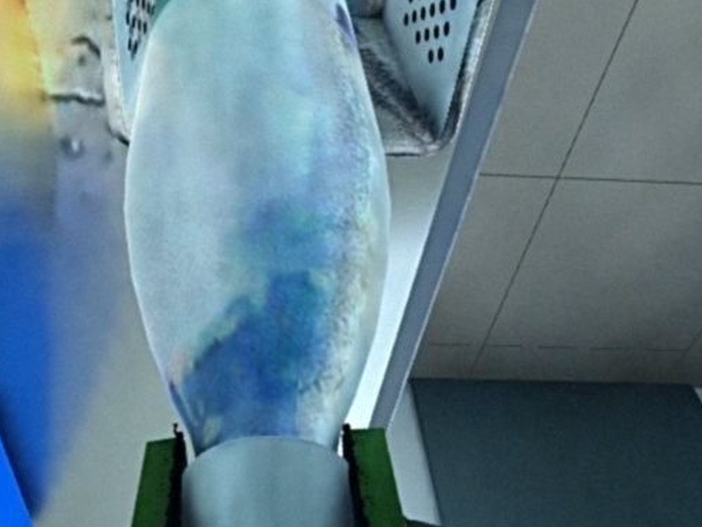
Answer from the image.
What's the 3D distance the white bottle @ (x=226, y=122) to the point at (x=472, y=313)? about 192.0 cm
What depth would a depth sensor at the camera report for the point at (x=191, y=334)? about 14.7 cm
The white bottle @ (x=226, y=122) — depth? about 16.8 cm
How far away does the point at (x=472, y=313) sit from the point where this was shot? about 204.6 cm
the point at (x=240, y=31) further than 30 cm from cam no
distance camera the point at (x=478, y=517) about 194.1 cm
